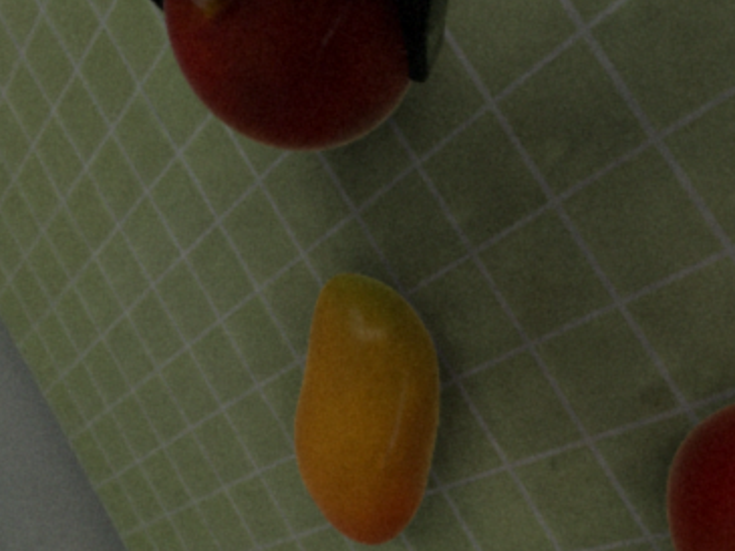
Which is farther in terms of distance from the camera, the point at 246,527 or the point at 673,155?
the point at 246,527

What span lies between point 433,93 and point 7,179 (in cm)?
35.3

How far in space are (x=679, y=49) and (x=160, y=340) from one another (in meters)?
0.318

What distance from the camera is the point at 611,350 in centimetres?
17.2

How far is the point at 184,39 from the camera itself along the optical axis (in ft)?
0.429

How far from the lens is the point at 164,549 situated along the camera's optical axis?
1.136 ft

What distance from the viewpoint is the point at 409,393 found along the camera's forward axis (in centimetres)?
16.6

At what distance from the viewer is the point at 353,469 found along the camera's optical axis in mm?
167

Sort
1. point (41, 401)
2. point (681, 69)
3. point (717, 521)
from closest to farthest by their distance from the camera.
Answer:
point (717, 521) → point (681, 69) → point (41, 401)

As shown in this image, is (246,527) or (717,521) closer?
(717,521)

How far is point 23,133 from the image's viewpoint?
13.13 inches

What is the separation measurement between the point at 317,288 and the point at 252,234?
0.166 ft

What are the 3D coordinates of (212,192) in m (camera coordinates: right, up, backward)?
(-0.090, 0.048, -0.258)

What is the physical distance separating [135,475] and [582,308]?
35.4 centimetres

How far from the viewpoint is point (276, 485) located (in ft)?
0.899

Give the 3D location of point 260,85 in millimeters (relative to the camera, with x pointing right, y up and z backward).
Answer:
(-30, 53, -125)

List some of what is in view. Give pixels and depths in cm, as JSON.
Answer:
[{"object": "orange yellow mango", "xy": [393, 358], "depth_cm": 16.5}]

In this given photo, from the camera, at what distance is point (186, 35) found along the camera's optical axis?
5.11 inches
